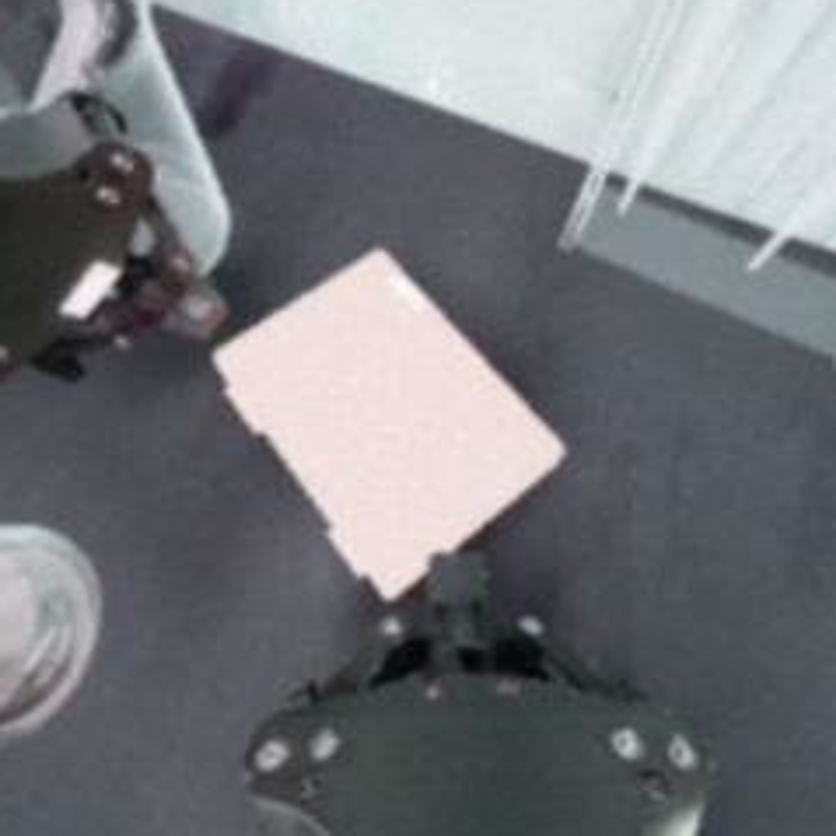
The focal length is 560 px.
A gripper closing on the pink pipette tip box located at x=414, y=442 needs an opening of about 8.1 cm.
The longest measurement of the pink pipette tip box located at x=414, y=442 is around 11.4 cm.
